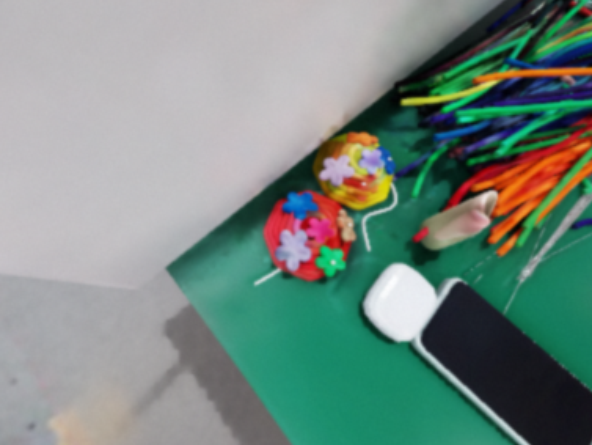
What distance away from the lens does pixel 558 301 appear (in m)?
0.263

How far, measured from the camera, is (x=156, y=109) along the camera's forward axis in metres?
0.085

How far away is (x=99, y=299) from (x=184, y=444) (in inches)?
21.13

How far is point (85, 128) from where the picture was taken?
0.233ft

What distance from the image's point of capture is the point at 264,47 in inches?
4.07

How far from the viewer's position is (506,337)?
23.0 cm

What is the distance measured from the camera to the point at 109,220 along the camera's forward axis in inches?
4.29

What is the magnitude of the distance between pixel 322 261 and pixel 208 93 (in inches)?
5.75

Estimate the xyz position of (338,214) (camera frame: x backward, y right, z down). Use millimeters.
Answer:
(-220, 34, -7)

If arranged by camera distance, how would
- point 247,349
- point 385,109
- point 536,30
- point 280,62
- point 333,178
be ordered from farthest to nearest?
1. point 536,30
2. point 385,109
3. point 333,178
4. point 247,349
5. point 280,62

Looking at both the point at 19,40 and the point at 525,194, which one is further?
the point at 525,194

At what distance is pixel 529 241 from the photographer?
275mm

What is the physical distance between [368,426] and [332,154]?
230 mm

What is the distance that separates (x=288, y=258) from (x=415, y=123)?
21.7 cm

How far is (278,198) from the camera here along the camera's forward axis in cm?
23.8

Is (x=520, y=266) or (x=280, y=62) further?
(x=520, y=266)

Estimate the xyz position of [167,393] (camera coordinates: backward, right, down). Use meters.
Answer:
(-0.754, -0.423, 0.550)

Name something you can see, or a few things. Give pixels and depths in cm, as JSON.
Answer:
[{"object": "long green pipe cleaner", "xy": [586, 156], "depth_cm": 27.0}, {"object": "long orange pipe cleaner", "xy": [509, 73], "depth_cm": 26.0}, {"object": "smartphone", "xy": [470, 348], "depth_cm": 22.2}]
